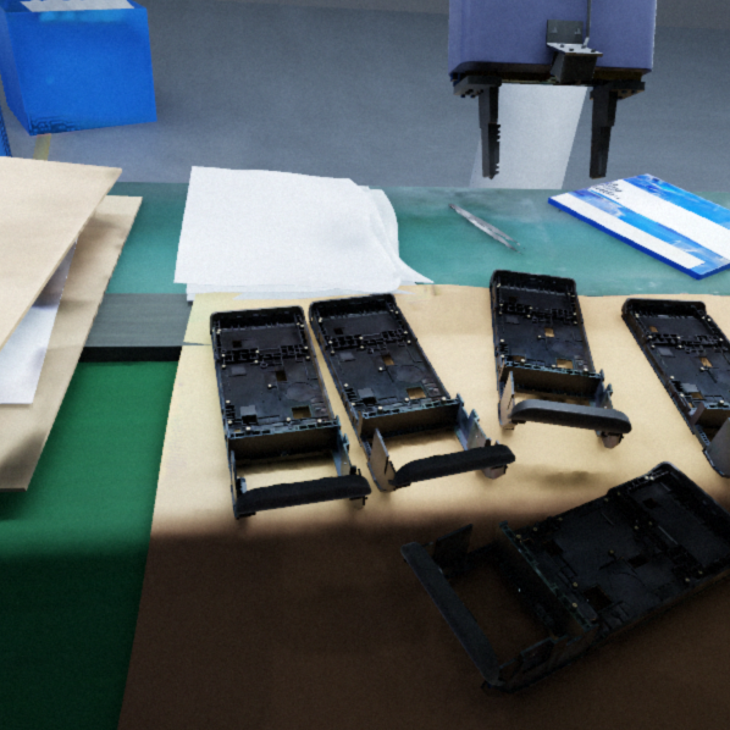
From where the picture was taken, the black plastic housing at (619,526) is about 16.8 in away.
In camera coordinates, point (510,178) has a depth of 47.3 in.
The image puts the white sheet at (283,225) at a depth of 26.0 in.
Of the pair point (374,719) and point (432,386), the one farther out is point (432,386).
Measured in 3D, the distance from point (501,426) to the white sheet at (283,225) is 12.2 in.
